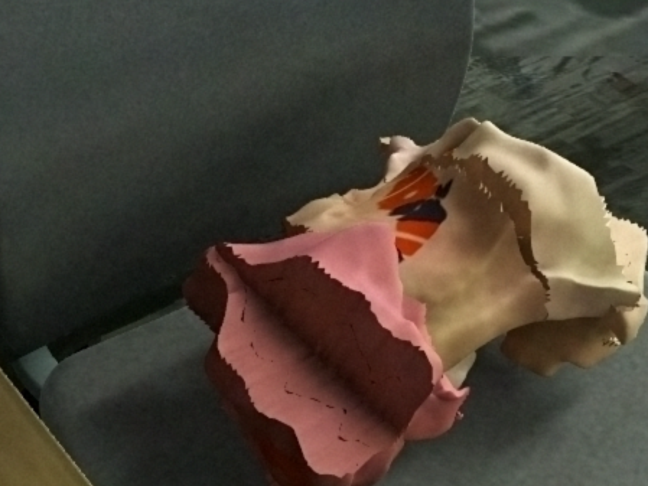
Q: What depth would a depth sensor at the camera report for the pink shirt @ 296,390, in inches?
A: That's 25.6 inches.
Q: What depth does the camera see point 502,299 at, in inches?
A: Somewhere near 28.1 inches.
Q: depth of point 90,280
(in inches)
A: The depth is 34.9 inches.
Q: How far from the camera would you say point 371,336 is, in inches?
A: About 25.2 inches.
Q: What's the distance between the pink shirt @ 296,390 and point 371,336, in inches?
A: Straight line: 2.2 inches.
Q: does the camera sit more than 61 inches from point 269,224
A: No.
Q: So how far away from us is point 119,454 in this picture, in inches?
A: 29.0 inches.
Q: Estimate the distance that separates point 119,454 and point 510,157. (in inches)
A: Approximately 13.1 inches.
